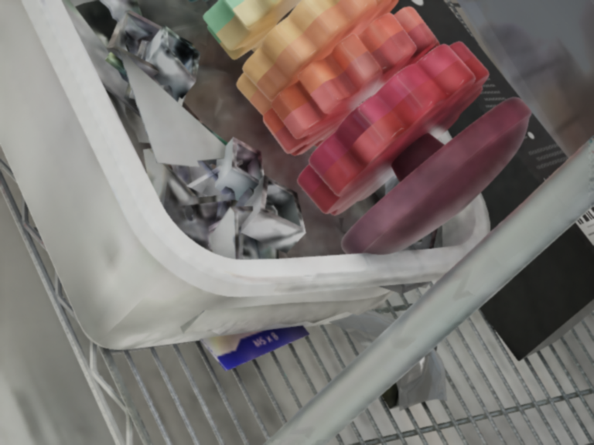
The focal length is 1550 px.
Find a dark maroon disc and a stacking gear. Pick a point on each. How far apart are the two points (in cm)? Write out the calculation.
Dark maroon disc: pixel (480, 145), depth ≈ 95.5 cm
Stacking gear: pixel (420, 104), depth ≈ 95.9 cm
Gap across the image ≈ 4.5 cm
Depth gap = 95.9 - 95.5 = 0.4 cm
Distance = √(gap across the image² + depth gap²) = √(4.5² + 0.4²) = 4.5 cm
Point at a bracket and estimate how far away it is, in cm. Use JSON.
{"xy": [236, 178], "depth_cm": 95.5}
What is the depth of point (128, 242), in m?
0.939
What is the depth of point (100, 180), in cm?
95.5
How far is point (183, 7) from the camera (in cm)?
109.7
